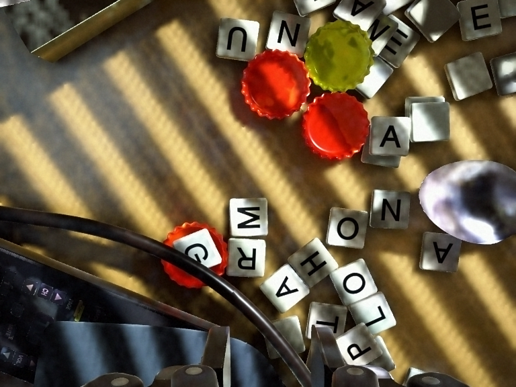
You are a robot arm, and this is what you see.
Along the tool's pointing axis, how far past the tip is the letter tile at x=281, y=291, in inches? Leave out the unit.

3.5

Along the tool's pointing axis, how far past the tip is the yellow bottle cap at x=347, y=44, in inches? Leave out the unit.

3.5

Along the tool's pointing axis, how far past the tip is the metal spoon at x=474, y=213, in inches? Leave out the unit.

3.6

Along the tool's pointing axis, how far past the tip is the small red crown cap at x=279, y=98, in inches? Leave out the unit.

3.7

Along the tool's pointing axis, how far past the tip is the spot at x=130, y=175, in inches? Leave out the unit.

3.7

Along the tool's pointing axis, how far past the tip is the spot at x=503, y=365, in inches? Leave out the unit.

3.7

